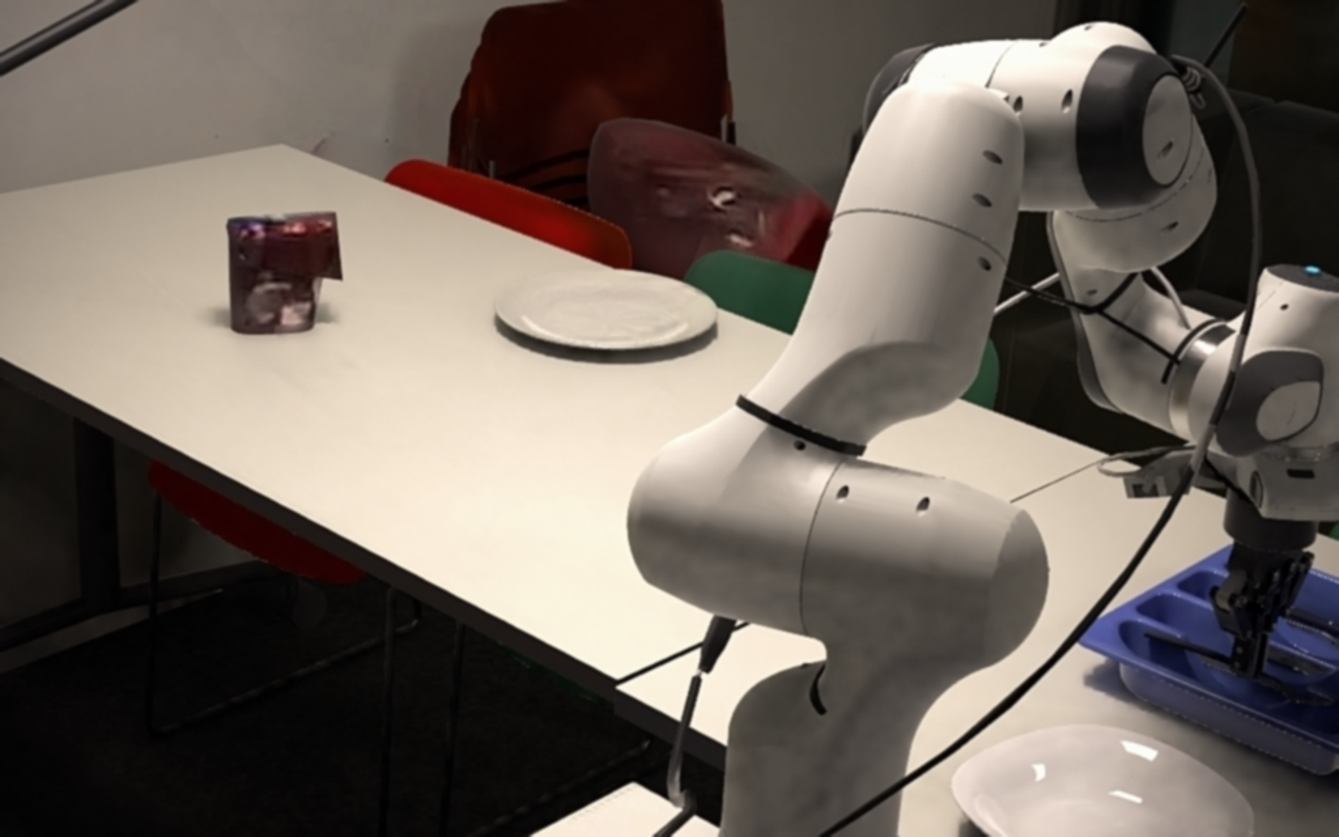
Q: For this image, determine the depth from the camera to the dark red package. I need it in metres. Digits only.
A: 2.71
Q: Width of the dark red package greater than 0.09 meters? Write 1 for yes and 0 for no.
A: 1
